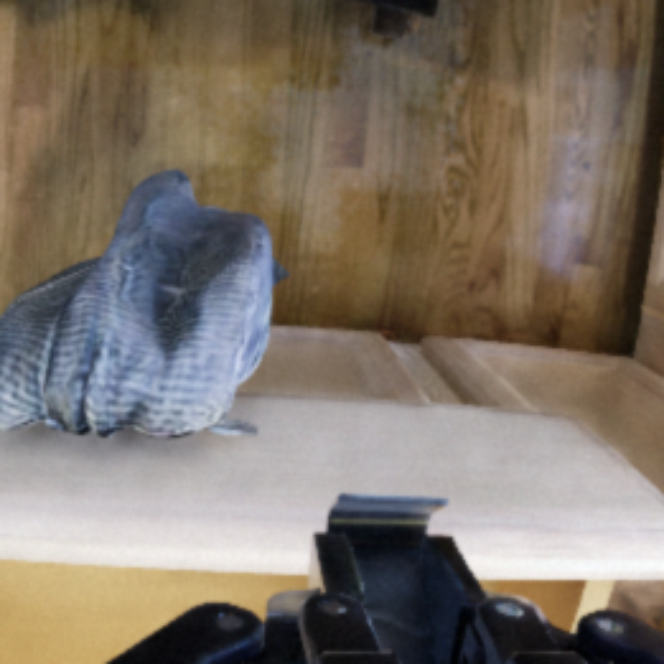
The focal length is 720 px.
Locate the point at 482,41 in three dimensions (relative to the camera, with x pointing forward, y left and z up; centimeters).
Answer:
(101.5, -22.6, 44.4)

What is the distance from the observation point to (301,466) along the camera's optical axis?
25.3 cm

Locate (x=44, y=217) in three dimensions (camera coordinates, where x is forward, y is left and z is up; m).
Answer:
(1.009, 0.422, 0.185)

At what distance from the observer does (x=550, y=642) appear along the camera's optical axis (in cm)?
10.8

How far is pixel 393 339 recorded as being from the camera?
110.8 cm

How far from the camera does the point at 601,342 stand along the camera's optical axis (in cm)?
114.3

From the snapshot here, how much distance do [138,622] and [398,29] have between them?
85.6 cm

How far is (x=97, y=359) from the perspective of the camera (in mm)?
246

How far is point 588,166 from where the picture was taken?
1073 millimetres

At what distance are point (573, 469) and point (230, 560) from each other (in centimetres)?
14.7

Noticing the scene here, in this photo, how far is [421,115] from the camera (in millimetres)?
1034

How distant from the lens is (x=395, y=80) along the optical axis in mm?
1018

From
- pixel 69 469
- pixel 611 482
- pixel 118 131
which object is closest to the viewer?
pixel 69 469

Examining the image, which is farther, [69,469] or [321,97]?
[321,97]

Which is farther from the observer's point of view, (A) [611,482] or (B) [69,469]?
(A) [611,482]

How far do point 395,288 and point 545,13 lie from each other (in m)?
0.500

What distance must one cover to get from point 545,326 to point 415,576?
1.021 meters

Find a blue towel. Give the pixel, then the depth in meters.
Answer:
(164, 329), 0.274 meters
